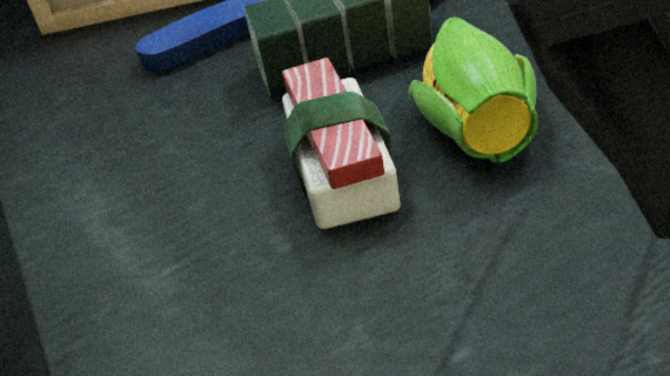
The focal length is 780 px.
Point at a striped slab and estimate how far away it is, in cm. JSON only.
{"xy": [361, 155], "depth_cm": 30.0}
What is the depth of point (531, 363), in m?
0.259
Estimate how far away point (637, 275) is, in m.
0.279
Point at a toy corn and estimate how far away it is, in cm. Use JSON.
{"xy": [468, 52], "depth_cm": 32.4}
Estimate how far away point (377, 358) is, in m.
0.271
